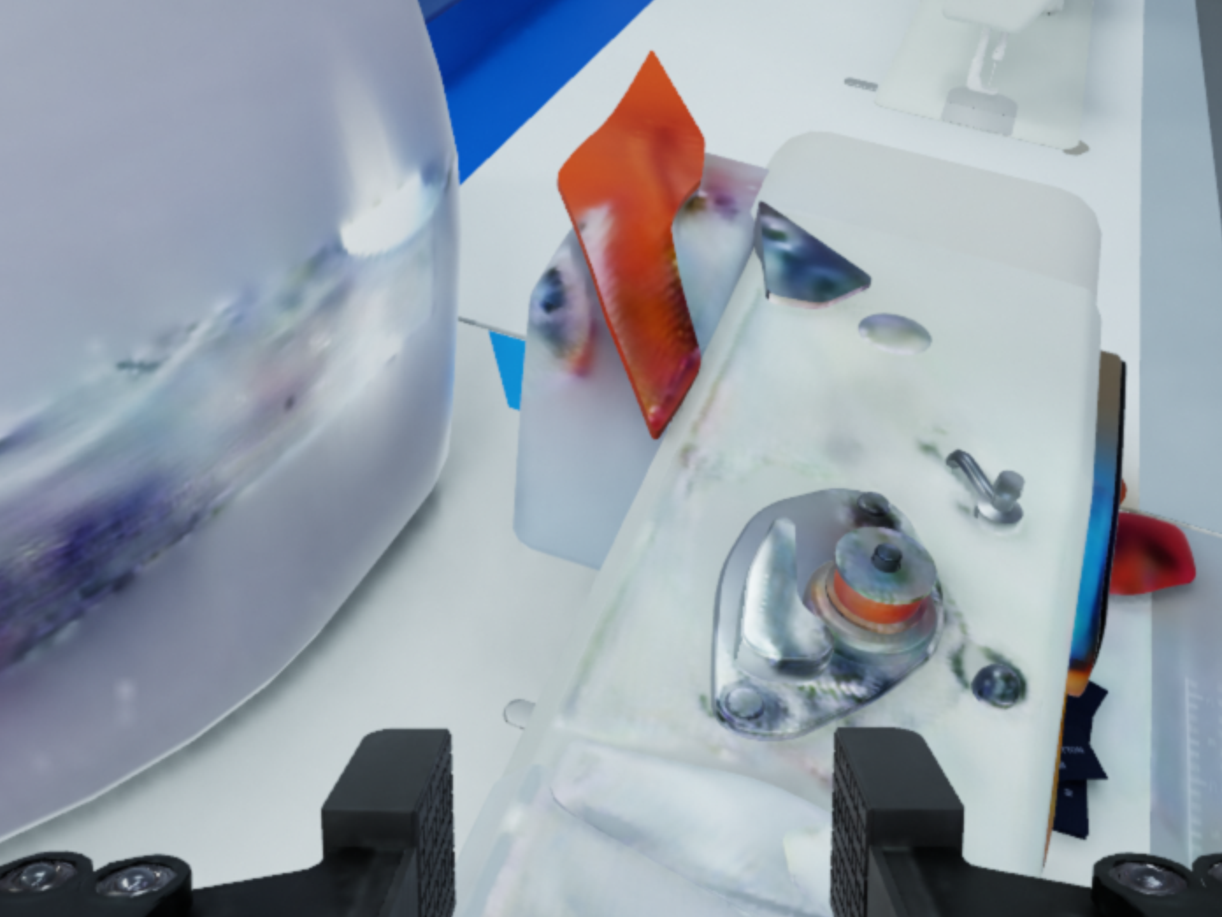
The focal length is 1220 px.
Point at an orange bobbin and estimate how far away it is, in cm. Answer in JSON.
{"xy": [889, 592], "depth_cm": 24.0}
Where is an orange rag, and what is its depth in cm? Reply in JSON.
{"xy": [638, 199], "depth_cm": 37.7}
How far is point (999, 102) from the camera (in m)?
1.09
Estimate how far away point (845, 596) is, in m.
0.24
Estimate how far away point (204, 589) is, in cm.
42.4
